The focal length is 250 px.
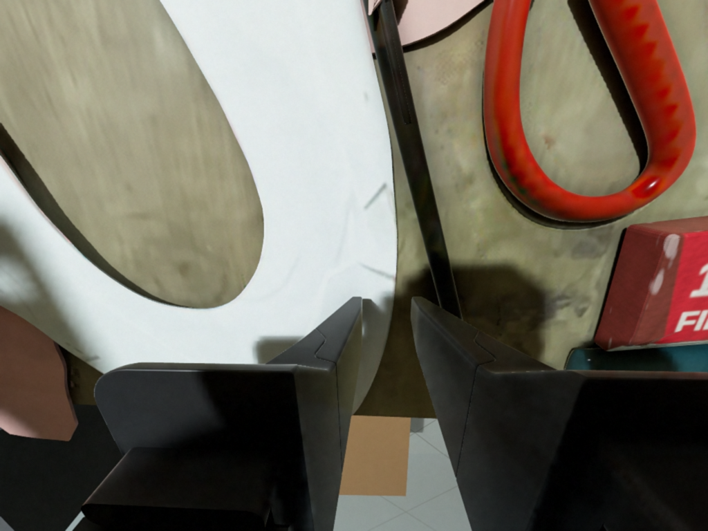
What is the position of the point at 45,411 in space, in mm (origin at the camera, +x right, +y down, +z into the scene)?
(-187, 88, 152)

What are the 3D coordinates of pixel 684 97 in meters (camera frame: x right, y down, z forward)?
(0.099, -0.051, 0.076)

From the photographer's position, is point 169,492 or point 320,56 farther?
point 320,56

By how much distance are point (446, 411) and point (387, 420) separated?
0.464 meters

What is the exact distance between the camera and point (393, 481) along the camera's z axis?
53.1 cm

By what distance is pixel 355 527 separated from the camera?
1.323 m

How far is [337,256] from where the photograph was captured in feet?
0.353

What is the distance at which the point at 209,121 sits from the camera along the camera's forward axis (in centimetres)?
9.3

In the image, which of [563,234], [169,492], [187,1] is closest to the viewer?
[169,492]

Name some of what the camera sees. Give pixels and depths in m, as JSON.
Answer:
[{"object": "black pen", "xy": [425, 198], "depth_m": 0.091}, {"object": "red handled scissors", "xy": [644, 42], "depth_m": 0.072}]

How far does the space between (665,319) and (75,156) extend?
239 mm

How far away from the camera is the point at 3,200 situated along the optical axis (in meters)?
0.100

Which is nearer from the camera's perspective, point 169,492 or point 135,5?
point 169,492

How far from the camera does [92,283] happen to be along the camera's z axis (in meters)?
0.114

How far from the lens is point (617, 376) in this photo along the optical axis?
3.0cm

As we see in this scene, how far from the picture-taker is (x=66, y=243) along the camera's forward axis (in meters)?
0.107

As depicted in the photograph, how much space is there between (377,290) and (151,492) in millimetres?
91

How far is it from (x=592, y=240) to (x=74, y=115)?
20.9 centimetres
